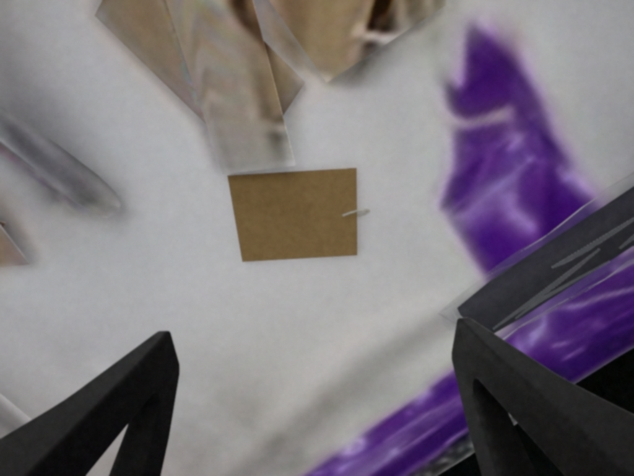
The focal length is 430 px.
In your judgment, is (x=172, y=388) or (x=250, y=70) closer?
(x=172, y=388)

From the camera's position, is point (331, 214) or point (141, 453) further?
point (331, 214)

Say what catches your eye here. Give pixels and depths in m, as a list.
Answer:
- brown flat strip (225, 50): 0.138 m
- brown paper tag (265, 232): 0.178 m

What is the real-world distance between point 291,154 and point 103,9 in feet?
0.243

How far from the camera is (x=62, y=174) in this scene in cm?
15.1

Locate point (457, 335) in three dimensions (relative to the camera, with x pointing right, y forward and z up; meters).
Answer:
(0.035, 0.108, -0.025)

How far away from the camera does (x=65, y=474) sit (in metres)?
0.065

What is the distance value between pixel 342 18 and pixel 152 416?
0.127m

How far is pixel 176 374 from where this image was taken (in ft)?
0.365

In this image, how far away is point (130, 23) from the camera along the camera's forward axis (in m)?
0.138

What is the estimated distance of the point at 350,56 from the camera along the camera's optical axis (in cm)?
14.4

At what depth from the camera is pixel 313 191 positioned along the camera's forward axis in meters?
0.169

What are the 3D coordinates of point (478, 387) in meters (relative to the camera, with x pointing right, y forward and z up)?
(0.037, 0.099, -0.034)

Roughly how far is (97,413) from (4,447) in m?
0.013

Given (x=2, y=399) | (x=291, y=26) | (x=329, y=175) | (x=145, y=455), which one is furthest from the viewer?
(x=2, y=399)

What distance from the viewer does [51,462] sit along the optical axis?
0.061m

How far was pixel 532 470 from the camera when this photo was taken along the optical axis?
0.291 ft

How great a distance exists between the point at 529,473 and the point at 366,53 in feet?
0.415
